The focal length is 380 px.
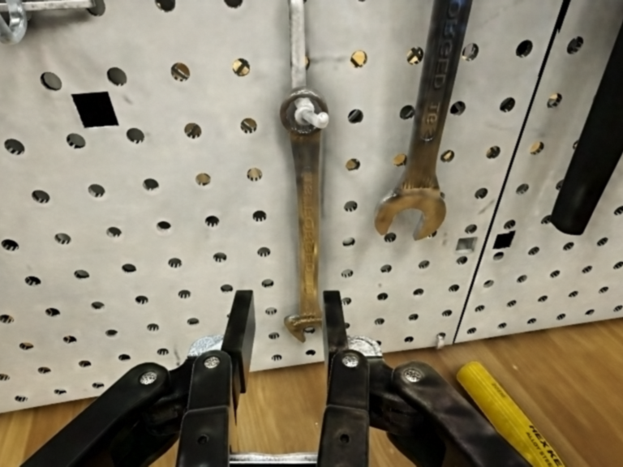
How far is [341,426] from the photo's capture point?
95 millimetres

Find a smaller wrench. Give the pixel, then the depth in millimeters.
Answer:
(307, 160), 178 millimeters

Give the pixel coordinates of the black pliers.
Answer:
[602,129]

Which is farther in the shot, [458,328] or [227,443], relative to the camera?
[458,328]

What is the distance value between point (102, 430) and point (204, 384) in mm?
27

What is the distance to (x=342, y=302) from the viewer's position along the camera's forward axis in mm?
259

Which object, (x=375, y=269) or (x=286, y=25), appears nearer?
(x=286, y=25)

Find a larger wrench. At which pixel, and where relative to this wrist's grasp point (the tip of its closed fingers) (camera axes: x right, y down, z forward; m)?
[437, 76], offset (0.059, -0.094, -0.019)

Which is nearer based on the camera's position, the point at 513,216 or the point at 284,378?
the point at 513,216

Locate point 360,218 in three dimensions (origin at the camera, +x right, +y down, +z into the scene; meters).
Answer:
(0.028, -0.009, 0.217)

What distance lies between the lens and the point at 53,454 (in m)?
0.091

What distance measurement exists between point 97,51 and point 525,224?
24.4 centimetres

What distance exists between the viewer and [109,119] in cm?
16.2

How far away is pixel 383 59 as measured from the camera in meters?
0.166

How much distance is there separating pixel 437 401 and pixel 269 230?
0.425 feet

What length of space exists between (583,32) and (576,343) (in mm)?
240

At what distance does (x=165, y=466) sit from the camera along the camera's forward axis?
23.8cm

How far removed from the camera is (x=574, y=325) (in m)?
0.320

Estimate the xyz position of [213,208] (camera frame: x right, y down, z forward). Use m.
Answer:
(-0.051, -0.013, 0.197)

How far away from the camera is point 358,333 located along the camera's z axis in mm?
278
